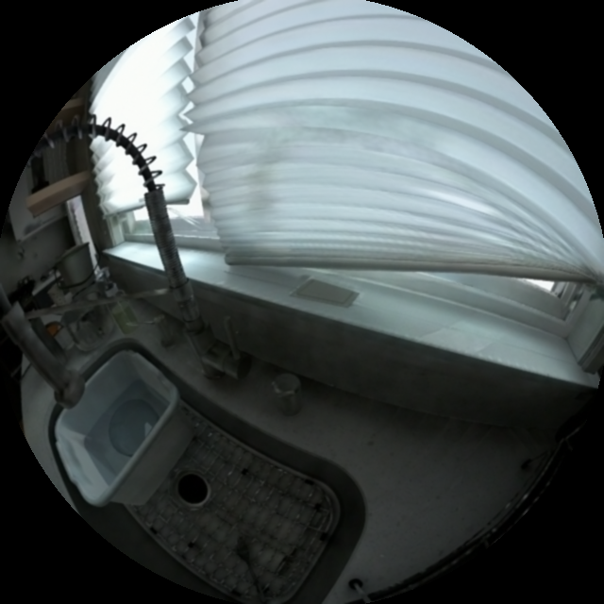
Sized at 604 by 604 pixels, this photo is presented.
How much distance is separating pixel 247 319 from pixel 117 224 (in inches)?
31.58

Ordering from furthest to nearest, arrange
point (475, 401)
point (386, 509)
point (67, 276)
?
point (67, 276) > point (475, 401) > point (386, 509)

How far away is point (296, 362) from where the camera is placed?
0.36 metres

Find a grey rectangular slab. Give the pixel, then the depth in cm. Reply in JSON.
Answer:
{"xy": [322, 292], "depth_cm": 28.5}

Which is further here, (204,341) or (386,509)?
(204,341)

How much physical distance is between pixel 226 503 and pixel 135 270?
2.295 feet

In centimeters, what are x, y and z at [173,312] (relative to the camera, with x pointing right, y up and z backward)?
(-35.4, -3.0, -51.0)

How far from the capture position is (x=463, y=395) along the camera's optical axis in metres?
0.24

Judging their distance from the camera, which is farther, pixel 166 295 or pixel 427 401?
pixel 166 295

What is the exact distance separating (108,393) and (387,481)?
70.7 centimetres

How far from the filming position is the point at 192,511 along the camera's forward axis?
280 millimetres

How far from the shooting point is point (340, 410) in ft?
1.02

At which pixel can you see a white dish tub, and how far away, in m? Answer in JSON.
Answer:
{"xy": [155, 452], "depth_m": 0.290}

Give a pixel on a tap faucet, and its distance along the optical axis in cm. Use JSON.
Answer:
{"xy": [218, 352], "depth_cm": 31.8}

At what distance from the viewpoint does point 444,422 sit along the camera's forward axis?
26.5 centimetres

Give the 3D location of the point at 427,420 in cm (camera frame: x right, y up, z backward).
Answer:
(21.0, -19.9, -27.5)

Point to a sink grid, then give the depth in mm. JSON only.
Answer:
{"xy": [322, 537], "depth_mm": 241}

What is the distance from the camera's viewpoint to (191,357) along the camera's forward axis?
40.4cm

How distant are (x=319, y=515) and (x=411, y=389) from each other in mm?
357

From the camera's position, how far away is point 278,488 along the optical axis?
36.0 cm

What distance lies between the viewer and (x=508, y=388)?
191 millimetres
